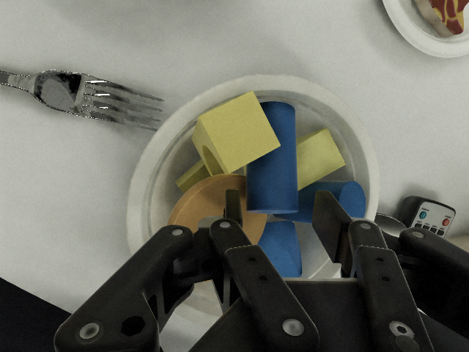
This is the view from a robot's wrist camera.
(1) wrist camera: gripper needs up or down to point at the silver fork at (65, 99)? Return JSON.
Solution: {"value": "up"}
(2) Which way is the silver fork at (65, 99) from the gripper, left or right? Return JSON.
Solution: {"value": "left"}
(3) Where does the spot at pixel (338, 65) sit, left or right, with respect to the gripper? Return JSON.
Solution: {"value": "right"}
